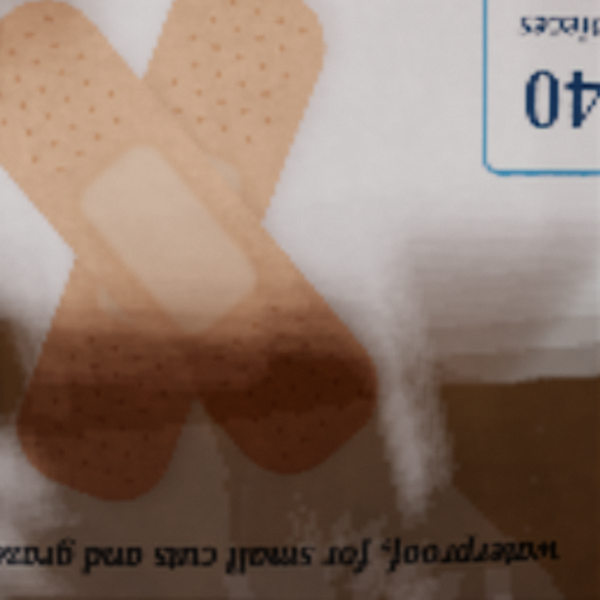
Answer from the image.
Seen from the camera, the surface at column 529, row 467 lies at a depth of 6.1cm.
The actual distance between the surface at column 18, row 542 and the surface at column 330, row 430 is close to 3.1cm.
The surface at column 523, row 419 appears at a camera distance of 6.0cm.
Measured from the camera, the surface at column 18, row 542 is 6.0cm away.
